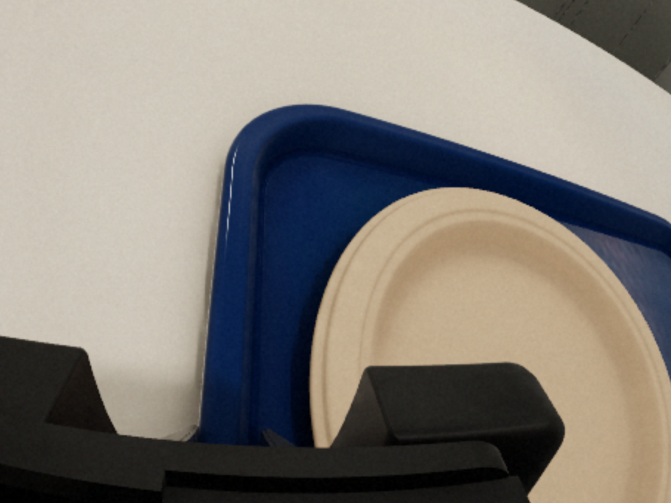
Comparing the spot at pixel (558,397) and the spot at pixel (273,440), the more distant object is the spot at pixel (558,397).
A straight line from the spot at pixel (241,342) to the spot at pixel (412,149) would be 0.15 m long.
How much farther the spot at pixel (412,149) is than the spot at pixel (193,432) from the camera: 0.14 m.
